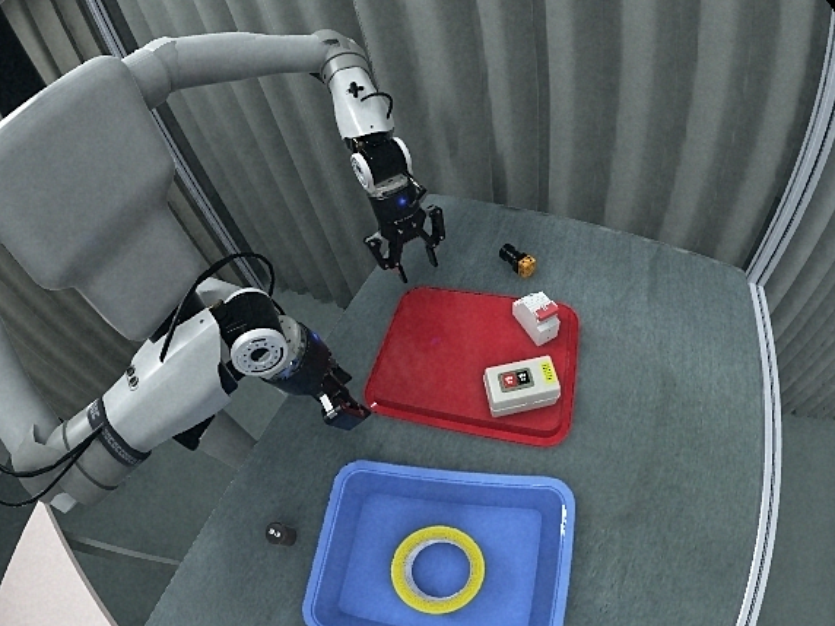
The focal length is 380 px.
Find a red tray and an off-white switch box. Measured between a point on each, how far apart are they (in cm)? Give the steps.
Red tray: pixel (438, 349), depth ≈ 58.7 cm
Off-white switch box: pixel (527, 377), depth ≈ 46.6 cm
Gap in the image plane ≈ 10.7 cm
Depth gap = 58.7 − 46.6 = 12.1 cm
Total distance = √(gap in the image plane² + depth gap²) = √(10.7² + 12.1²) = 16.2 cm
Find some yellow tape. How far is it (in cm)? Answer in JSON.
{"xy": [409, 597], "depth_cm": 35.3}
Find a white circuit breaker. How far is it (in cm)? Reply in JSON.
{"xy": [537, 308], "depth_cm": 52.1}
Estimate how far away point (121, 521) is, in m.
1.290
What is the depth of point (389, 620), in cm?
37.6
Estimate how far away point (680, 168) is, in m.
0.537
